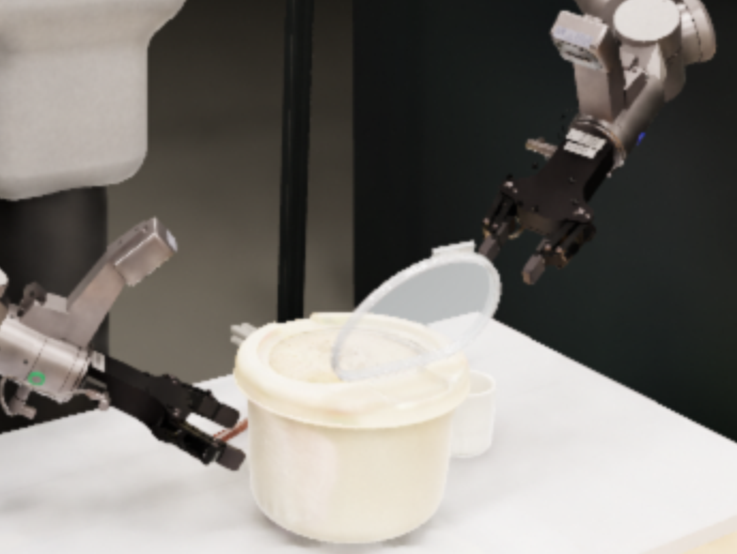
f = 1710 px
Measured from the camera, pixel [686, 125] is 9ft away.
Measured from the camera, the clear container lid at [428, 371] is 5ft away.
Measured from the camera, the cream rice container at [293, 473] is 5ft away.
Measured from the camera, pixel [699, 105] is 9ft away.
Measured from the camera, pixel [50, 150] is 5ft away.
